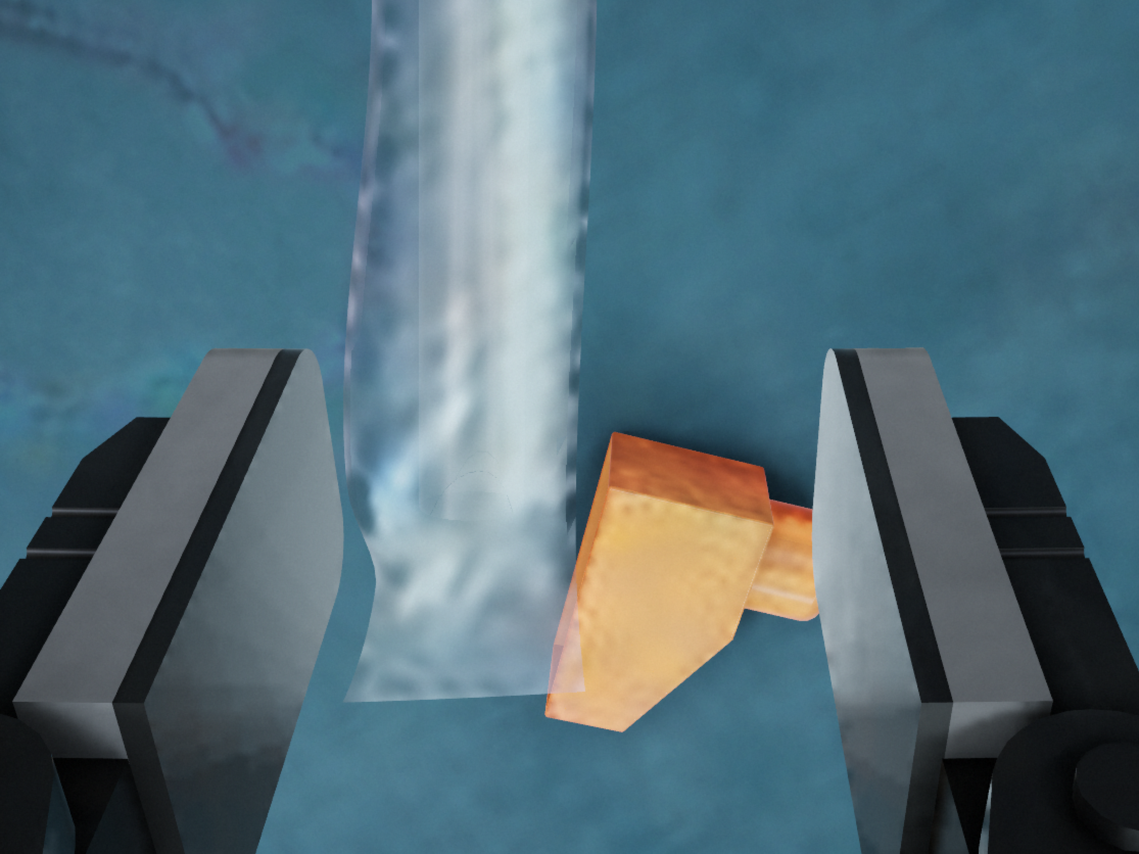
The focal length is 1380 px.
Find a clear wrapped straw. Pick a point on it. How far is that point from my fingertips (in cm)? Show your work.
Where the fingertips would meet: at (571, 494), depth ~ 10.1 cm
Clear wrapped straw: at (515, 159), depth ~ 13.6 cm
Ahead = object depth - fingertip depth = 13.6 - 10.1 = 3.5 cm
Right of the fingertips ~ -0.8 cm
Down from the fingertips ~ -3.0 cm
Straight-line distance = sqrt(ahead**2 + right**2 + down**2) = sqrt(3.5**2 + (-0.8)**2 + (-3.0)**2) = 4.7 cm
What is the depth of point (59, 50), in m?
0.30
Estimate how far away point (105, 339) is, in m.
0.32
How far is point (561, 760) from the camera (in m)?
0.37
